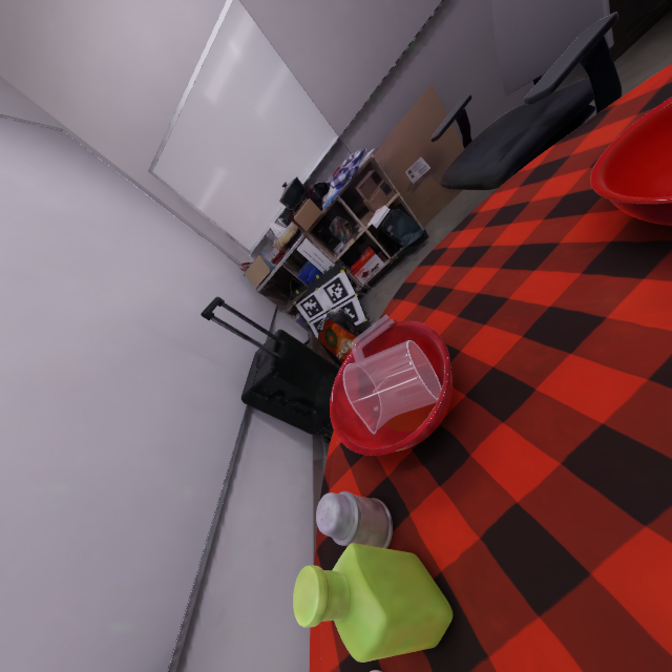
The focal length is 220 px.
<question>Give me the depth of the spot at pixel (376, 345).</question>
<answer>The range from the camera to the spot at pixel (376, 345) is 31.9 cm.</answer>
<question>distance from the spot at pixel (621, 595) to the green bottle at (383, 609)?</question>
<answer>Straight-line distance, the spot at pixel (621, 595) to the green bottle at (383, 609): 12.6 cm.</answer>
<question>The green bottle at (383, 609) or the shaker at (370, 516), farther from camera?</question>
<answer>In terms of distance to the camera, between the green bottle at (383, 609) and the shaker at (370, 516) the larger belongs to the shaker.</answer>
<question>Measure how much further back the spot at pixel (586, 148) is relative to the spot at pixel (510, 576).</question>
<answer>From the viewpoint, the spot at pixel (586, 148) is farther than the spot at pixel (510, 576) by approximately 15.1 cm.</answer>
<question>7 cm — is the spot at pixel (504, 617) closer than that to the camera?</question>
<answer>No</answer>
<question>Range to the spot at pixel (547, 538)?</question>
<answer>The depth at the spot at pixel (547, 538) is 14.2 cm.</answer>
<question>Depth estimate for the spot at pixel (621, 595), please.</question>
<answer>The photo places the spot at pixel (621, 595) at a depth of 11.5 cm.</answer>
